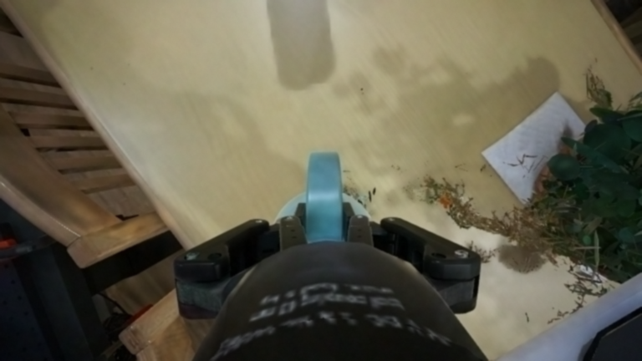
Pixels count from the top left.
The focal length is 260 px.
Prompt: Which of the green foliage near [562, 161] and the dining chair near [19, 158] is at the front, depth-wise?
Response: the green foliage

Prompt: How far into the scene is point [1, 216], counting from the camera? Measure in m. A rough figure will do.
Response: about 0.39 meters

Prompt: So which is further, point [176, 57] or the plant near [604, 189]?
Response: point [176, 57]

